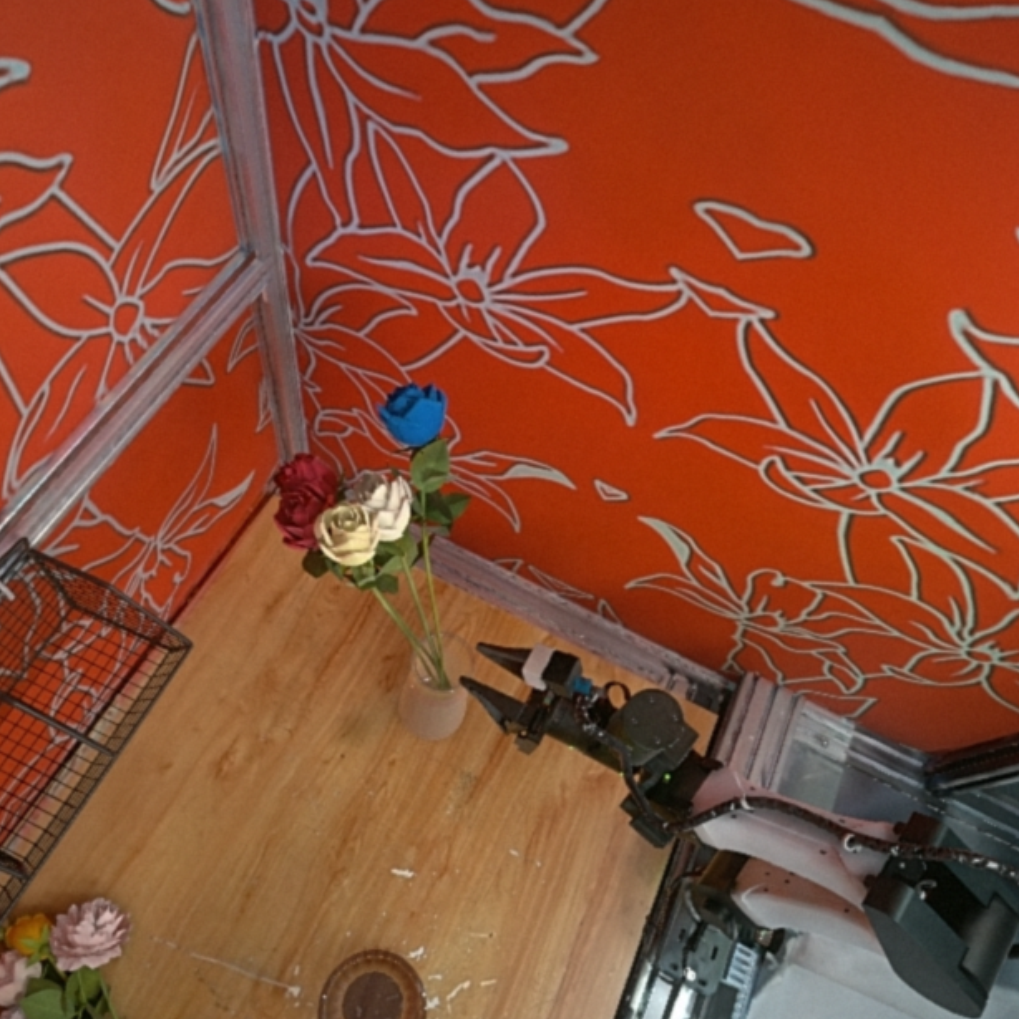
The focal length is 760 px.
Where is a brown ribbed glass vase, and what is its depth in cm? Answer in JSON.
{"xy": [372, 998], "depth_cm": 86.2}
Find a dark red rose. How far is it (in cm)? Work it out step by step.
Location: (282, 478)
Edge pixels: (279, 472), (343, 480)
Span in pixels = sqrt((343 - 279)**2 + (480 - 472)**2) = 64 px
Actual span ~ 5.8 cm
Distance from the camera = focal length * actual span / span in pixels = 760 * 5.8 / 64 = 68.9 cm
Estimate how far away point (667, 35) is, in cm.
47.4
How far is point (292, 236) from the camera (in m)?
0.78
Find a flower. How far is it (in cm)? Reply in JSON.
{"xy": [410, 419], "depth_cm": 63.2}
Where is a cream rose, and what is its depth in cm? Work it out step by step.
Location: (354, 540)
Edge pixels: (317, 539), (376, 546)
Span in pixels = sqrt((376 - 317)**2 + (546 - 539)**2) = 59 px
Actual span ~ 4.7 cm
Distance from the camera = focal length * actual span / span in pixels = 760 * 4.7 / 59 = 60.5 cm
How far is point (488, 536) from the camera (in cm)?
110.9
